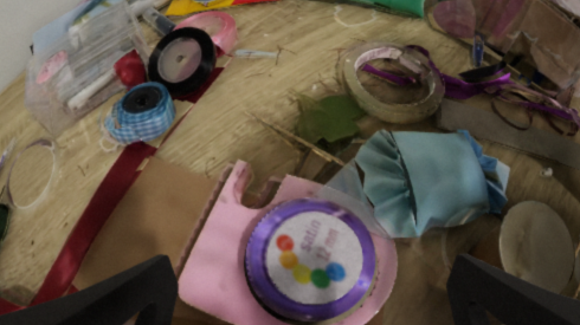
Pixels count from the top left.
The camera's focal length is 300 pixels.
1. Are the gripper and the purple ribbon roll at [337, 259] aligned to within 17 mm?
No
2. Find which of the pink tape dispenser at [218, 254] and the black ribbon roll at [179, 57] is closer to the robot's fingertips. Use a full sentence.
Of the black ribbon roll at [179, 57] and the pink tape dispenser at [218, 254], the fingertips are closer to the pink tape dispenser.
3. Tell me the along-axis distance from the gripper's tips to the purple ribbon roll at [337, 259]. (Unit: mm) Use a full sentence.
Depth-wise, along the approach, the purple ribbon roll at [337, 259] lies in front of the fingers by 53 mm.
4. Along the approach vector, what's the offset from the TCP to the spot at [281, 299] in mm? Use a full sentence.
The approach-axis offset between the TCP and the spot at [281, 299] is 37 mm.
5. Within 30 mm, is the end effector aimed at the spot at [281, 299]?
No
